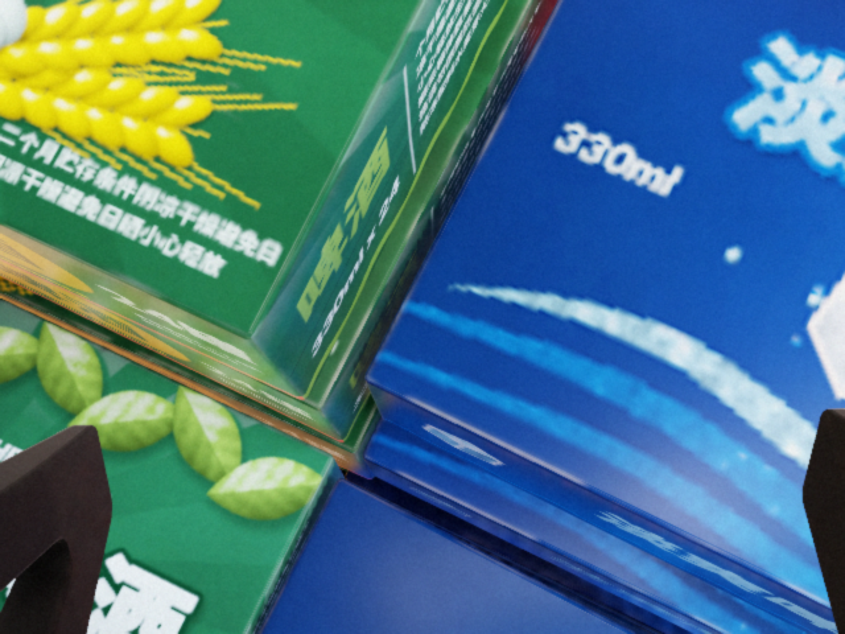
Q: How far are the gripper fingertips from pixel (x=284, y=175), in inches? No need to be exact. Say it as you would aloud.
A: eight inches
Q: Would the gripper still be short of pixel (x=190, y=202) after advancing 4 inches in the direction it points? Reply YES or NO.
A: YES
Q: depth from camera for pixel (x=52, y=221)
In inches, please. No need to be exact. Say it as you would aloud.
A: twelve inches
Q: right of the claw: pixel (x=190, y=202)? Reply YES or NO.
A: NO
